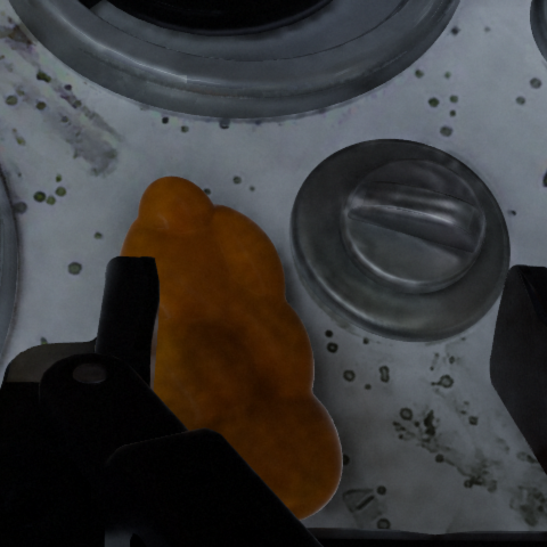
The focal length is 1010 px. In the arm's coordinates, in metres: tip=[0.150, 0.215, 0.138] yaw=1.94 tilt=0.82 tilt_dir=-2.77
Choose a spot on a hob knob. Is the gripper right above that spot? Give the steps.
Hob knob: pixel (438, 243)
Where the gripper would land: (292, 375)
Error right in the picture ≈ 0.036 m
Error up in the picture ≈ 0.035 m
Picture right, in the arm's axes = (cos(yaw), sin(yaw)) = (cos(1.94), sin(1.94)) = (-0.361, 0.933)
Picture up, in the arm's axes = (-sin(yaw), cos(yaw)) = (-0.933, -0.361)
Move = error right · picture right + error up · picture up = 0.036 · (-0.361, 0.933) + 0.035 · (-0.933, -0.361) = (-0.046, 0.021) m
New position = tip + move = (0.150, 0.215) + (-0.046, 0.021) = (0.104, 0.236) m
Distance to move = √((-0.046)² + 0.021²) = 0.051 m
Lined up (within 0.02 m)? 0.051 ≥ 0.02, so no
